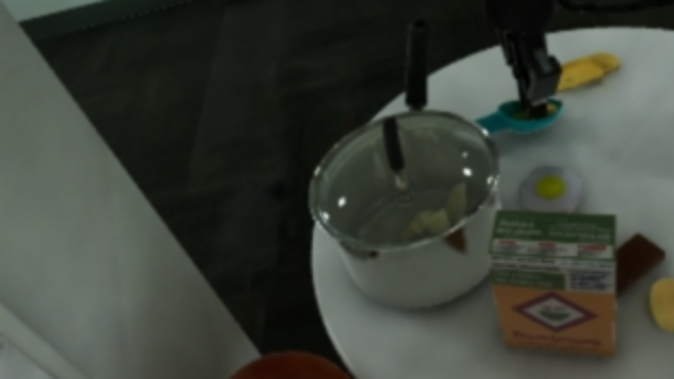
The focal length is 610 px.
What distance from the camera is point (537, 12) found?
21.32 inches

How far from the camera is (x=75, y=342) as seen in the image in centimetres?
47.3

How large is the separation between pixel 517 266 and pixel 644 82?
398 millimetres

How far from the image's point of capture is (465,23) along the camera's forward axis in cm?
225.4

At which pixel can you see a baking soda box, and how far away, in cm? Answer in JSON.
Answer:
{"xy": [537, 301], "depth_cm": 44.1}

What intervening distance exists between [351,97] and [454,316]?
1630 millimetres

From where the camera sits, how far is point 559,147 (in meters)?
0.645

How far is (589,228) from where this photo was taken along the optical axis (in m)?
0.416

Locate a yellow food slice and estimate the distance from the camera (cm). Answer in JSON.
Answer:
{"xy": [672, 296], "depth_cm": 47.1}

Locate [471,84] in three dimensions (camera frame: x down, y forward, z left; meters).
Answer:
(-0.139, 0.774, -0.180)

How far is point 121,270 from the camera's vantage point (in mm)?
549

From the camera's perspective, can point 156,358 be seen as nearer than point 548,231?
No

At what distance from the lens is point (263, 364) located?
51.2 centimetres

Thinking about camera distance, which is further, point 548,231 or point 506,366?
point 506,366

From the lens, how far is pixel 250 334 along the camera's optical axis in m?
1.532

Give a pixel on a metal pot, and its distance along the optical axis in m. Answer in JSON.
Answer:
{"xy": [462, 244], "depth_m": 0.510}

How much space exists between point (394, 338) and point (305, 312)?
3.267ft

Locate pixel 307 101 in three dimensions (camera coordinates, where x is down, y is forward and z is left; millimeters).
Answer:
(-311, 2171, 89)

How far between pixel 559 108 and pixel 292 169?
1.319 metres

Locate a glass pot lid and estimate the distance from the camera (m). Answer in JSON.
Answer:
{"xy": [419, 169], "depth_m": 0.526}

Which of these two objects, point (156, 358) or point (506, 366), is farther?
point (156, 358)

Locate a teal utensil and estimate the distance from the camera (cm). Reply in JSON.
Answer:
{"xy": [513, 123], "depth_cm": 65.6}
